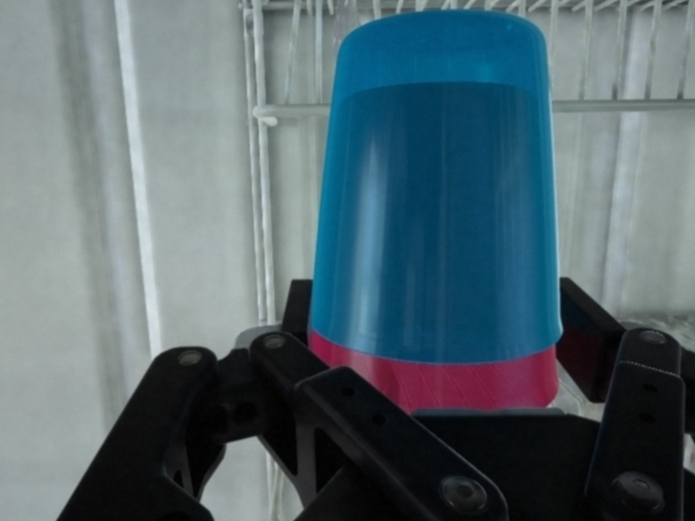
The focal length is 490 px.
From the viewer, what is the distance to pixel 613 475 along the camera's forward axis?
0.073 meters

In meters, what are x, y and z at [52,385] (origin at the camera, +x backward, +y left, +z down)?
(-0.351, 0.211, 0.090)

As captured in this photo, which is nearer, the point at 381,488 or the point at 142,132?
the point at 381,488

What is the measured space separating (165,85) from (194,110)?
23 mm

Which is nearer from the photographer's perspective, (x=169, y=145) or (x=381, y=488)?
(x=381, y=488)

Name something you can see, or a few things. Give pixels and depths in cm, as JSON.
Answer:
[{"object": "blue cup", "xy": [400, 227], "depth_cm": 11.9}]

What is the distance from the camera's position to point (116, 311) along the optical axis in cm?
34.6

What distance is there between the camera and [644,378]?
94mm

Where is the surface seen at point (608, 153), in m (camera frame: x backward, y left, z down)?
(-0.329, -0.172, -0.071)

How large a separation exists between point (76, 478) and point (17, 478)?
0.142 feet

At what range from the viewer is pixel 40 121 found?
31.1cm

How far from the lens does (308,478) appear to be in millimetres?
100

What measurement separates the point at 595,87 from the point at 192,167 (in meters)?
0.264

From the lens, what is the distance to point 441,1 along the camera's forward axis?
0.957ft

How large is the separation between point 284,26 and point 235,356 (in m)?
0.244

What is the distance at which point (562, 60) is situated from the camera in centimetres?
31.0

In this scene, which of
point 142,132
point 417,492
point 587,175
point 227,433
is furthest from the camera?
point 587,175

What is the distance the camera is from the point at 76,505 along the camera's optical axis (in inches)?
2.86
